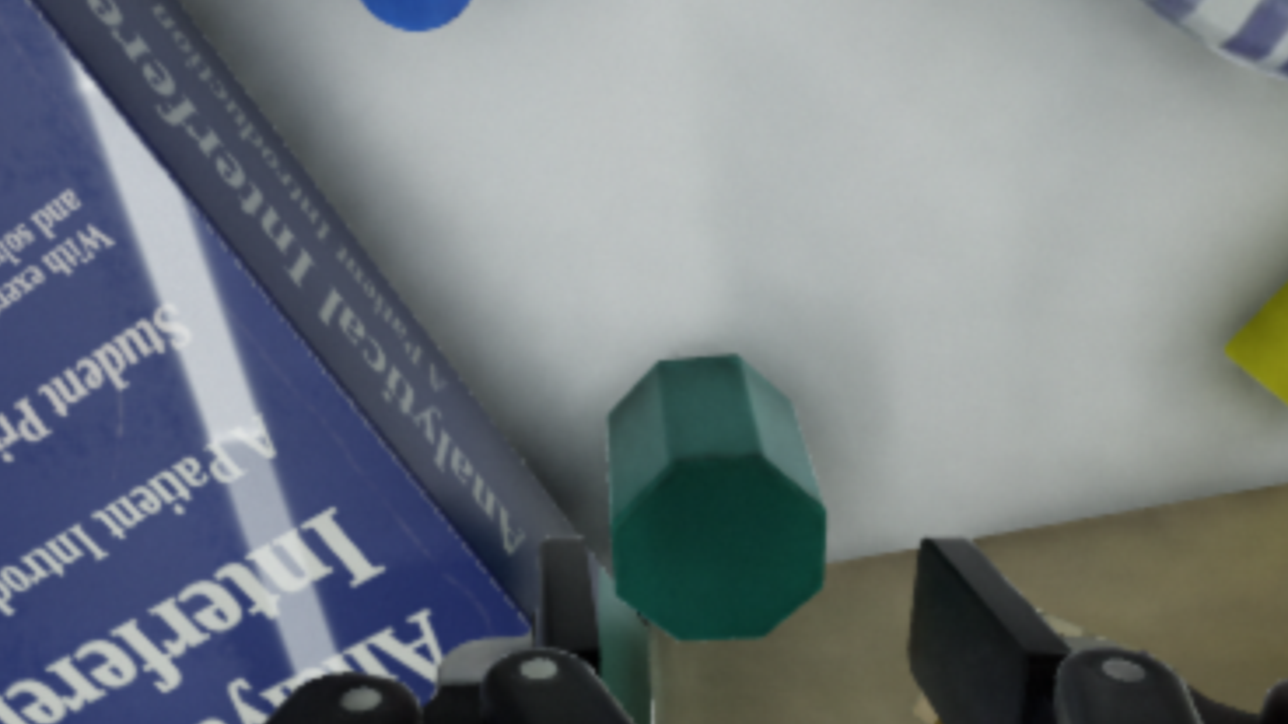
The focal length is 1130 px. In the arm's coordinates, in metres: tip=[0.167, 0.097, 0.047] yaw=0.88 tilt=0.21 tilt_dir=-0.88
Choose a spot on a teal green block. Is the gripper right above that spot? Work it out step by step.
Teal green block: at (726, 561)
Where the gripper would land: (725, 491)
Offset right in the picture ≈ 0.001 m
Offset up in the picture ≈ -0.014 m
Picture right, in the arm's axes = (cos(yaw), sin(yaw)) = (cos(0.88), sin(0.88)) = (0.637, 0.771)
Picture up, in the arm's axes = (-sin(yaw), cos(yaw)) = (-0.771, 0.637)
Move = offset right × picture right + offset up × picture up = 0.001 × (0.637, 0.771) + (-0.014) × (-0.771, 0.637) = (0.011, -0.008) m
Target = tip + move = (0.167, 0.097) + (0.011, -0.008) = (0.178, 0.089) m
Distance to move = √(0.011² + (-0.008)²) = 0.014 m
Lined up (within 0.02 m)? 0.014 < 0.02, so yes
